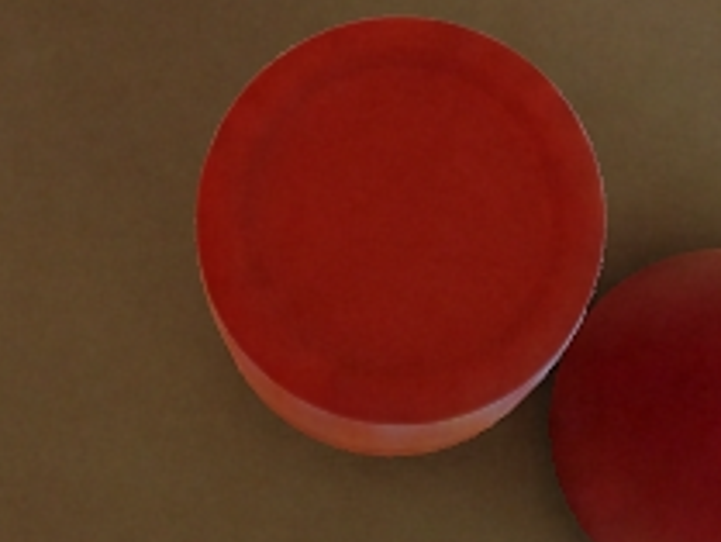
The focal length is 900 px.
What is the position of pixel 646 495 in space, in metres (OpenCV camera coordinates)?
(0.048, 0.037, 0.147)

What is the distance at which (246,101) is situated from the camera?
116 millimetres

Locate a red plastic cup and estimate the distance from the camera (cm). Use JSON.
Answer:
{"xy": [422, 298], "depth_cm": 11.3}

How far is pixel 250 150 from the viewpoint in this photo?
0.114 metres

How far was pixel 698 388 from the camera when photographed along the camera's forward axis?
132 millimetres

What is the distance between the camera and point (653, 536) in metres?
0.151

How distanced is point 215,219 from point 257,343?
0.016 metres

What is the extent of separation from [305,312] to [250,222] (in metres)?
0.013

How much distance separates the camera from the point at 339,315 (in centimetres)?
11.3

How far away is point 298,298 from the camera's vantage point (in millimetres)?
113

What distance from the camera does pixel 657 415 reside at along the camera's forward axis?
14.3 centimetres

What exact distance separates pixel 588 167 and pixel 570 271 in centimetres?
1.3

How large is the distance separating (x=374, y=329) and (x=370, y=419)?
0.037ft

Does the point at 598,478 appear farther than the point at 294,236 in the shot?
Yes

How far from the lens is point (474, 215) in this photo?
114 mm

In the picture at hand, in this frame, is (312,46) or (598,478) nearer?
(312,46)

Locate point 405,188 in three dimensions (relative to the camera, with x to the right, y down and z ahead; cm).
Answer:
(0.6, -1.0, 11.4)
